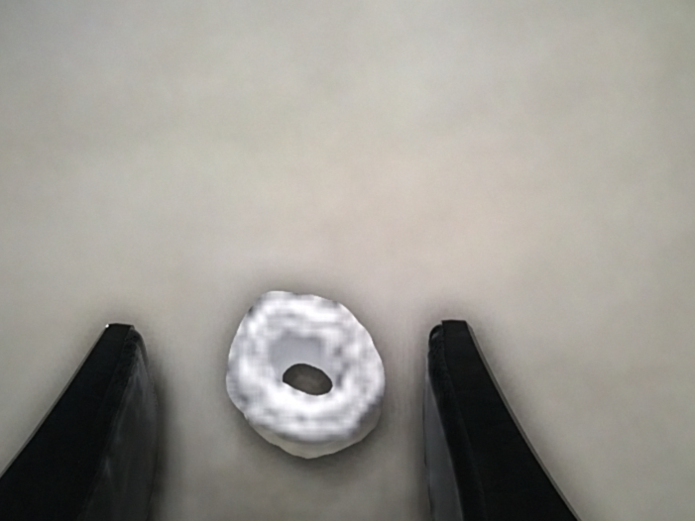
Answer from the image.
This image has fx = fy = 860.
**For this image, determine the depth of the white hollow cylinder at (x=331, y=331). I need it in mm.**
108mm

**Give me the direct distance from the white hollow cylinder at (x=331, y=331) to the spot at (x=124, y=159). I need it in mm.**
54mm

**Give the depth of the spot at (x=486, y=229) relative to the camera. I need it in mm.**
137mm

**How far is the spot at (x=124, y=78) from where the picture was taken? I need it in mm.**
145mm

